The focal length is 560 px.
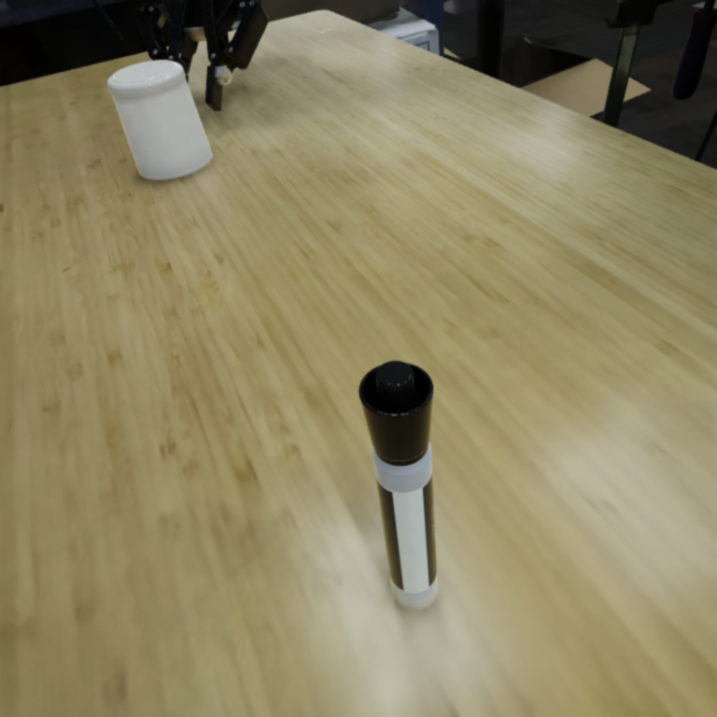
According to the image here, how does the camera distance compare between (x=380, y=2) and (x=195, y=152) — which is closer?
(x=195, y=152)

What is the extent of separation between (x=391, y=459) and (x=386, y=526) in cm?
3.8

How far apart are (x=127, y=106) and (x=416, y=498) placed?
45.9 centimetres

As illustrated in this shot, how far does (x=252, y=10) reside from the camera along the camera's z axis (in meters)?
0.54

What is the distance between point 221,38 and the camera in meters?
0.56

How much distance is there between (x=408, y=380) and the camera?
0.13 metres

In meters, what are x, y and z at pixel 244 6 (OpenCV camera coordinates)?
(-0.112, -0.346, 0.544)

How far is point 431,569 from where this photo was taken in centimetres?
19.4

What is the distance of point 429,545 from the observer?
0.596 feet

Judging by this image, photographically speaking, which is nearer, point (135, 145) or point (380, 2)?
point (135, 145)

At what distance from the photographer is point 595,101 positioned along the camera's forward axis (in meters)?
1.51

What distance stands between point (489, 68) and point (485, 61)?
21 mm

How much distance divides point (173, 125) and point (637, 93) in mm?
1477

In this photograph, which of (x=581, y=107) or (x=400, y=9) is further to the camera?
(x=581, y=107)

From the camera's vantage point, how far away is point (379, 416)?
0.13 m

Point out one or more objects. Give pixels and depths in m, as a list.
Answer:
- white mug (164,131): 0.487 m
- marker (416,512): 0.163 m

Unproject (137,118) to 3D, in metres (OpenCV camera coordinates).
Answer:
(-0.190, -0.207, 0.478)

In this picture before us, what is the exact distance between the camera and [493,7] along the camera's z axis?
1.20 metres
